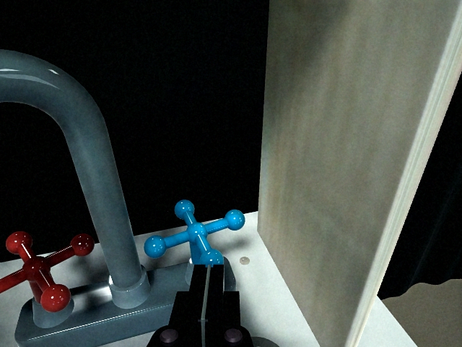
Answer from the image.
gripper tip distance to the blue faucet handle at 237,217: 4.7 cm
gripper move toward the surface at 307,319: 5.8 cm right, then 4.4 cm down, then 3.4 cm forward
claw alignment to the surface at 183,233: 1.7 cm left, then 1.5 cm up
gripper advance to level with the surface at 183,233: 3.1 cm
range to the surface at 195,237 from gripper tips: 3.4 cm
